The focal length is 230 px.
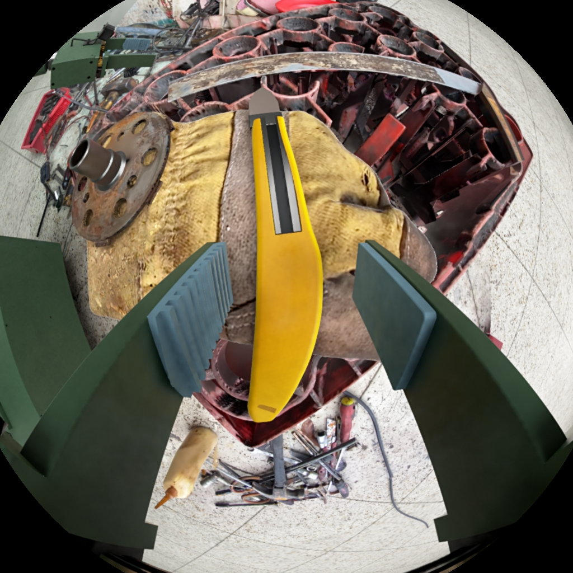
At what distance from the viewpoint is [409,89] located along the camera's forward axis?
0.146 metres

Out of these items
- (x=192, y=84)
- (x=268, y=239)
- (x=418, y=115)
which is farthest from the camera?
(x=418, y=115)

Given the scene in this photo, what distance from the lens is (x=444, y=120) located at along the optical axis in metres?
0.214

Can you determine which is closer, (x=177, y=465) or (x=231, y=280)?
(x=231, y=280)

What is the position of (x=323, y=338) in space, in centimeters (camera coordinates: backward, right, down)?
(-9.9, 1.7, 2.3)

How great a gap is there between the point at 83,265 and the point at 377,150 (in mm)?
616

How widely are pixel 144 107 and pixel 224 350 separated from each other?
193 millimetres

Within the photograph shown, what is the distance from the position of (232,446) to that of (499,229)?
825 millimetres

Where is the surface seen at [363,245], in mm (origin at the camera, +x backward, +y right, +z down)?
(-72, 26, -14)

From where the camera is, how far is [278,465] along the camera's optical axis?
372 millimetres

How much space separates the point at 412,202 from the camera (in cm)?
24.4

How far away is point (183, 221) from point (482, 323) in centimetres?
60.3

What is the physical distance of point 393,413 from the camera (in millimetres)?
399

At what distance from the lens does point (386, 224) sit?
0.320 feet

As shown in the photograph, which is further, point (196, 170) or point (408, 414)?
point (408, 414)

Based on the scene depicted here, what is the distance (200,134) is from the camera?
0.322 ft

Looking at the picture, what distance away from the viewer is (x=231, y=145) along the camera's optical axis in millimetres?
100
